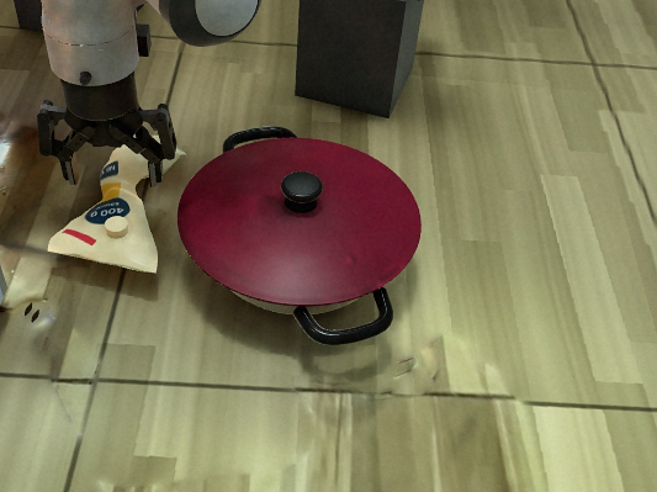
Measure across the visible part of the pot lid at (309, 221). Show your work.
True size ≈ 26.4 cm
Endpoints: (177, 221), (421, 221)
Apparent size = 421 - 177 = 244 px
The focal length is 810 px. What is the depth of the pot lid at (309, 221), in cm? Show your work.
Depth = focal length * true size / apparent size = 810 * 26.4 / 244 = 87.6 cm
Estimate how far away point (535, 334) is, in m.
0.870
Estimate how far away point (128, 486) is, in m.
0.720
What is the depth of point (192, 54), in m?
1.217
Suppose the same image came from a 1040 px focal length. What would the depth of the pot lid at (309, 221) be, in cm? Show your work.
Depth = focal length * true size / apparent size = 1040 * 26.4 / 244 = 112.5 cm
